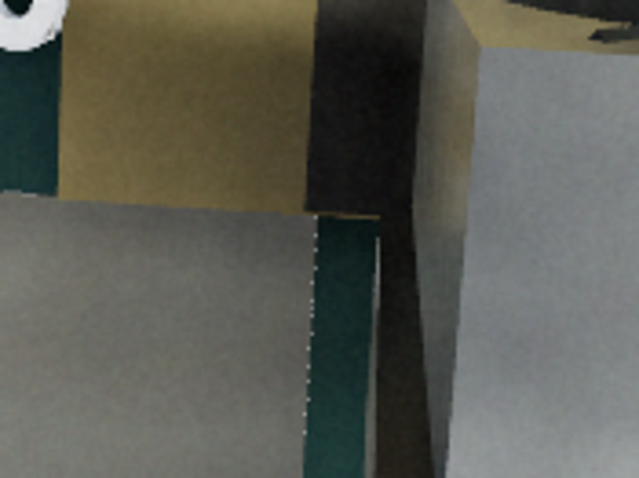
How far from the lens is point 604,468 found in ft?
0.35

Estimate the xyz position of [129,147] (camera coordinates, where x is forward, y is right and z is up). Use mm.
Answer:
(229, -30, 15)

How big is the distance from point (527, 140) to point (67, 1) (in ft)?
0.45

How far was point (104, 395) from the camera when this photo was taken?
242mm

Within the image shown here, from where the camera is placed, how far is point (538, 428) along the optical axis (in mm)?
106

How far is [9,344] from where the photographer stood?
0.24 m

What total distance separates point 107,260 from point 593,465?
5.56 inches

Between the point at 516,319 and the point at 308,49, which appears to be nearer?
the point at 516,319

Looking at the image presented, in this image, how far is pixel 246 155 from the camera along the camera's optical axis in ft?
0.75

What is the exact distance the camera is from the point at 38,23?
22.3 centimetres

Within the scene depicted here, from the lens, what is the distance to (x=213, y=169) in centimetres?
23.0

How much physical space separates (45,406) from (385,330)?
0.312 ft

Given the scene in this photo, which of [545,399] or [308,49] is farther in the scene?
[308,49]

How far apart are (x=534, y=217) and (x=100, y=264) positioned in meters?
0.14

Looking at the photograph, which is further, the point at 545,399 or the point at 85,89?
the point at 85,89

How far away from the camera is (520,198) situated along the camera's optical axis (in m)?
0.10

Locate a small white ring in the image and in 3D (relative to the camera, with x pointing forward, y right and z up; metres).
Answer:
(45, 12), at (0.222, -0.043, 0.035)

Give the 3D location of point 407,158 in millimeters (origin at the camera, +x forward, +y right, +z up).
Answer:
(226, 14, 13)
